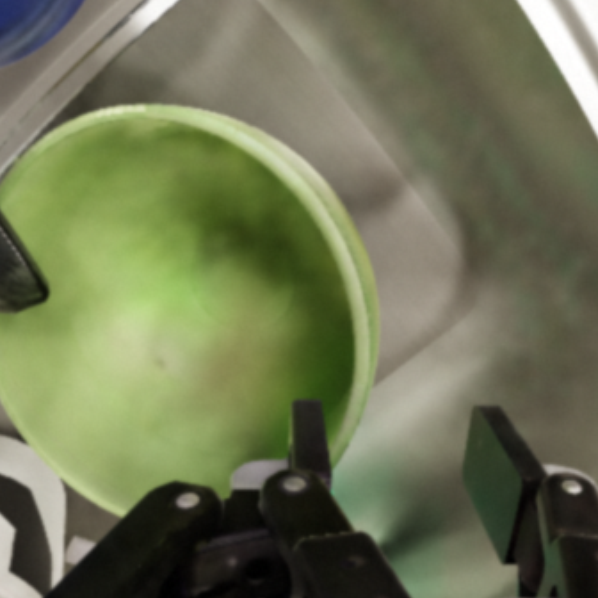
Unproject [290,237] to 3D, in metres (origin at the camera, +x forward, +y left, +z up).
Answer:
(0.274, 0.003, 0.024)

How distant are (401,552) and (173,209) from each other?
178mm

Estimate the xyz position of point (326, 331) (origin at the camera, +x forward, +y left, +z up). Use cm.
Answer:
(27.0, -1.1, -1.3)

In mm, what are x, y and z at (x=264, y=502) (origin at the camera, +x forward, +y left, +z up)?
(115, 6, -34)

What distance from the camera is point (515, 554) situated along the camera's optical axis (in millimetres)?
132

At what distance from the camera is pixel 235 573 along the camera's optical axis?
0.372 feet

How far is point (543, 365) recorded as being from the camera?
1.052 feet

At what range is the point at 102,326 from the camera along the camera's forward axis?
0.941 feet

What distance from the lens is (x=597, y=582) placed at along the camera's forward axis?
8.8cm

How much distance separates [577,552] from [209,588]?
0.061 metres

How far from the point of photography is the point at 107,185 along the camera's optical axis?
0.862 ft

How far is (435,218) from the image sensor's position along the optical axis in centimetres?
31.0

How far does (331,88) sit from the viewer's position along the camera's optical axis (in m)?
0.279

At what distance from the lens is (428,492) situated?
0.315m
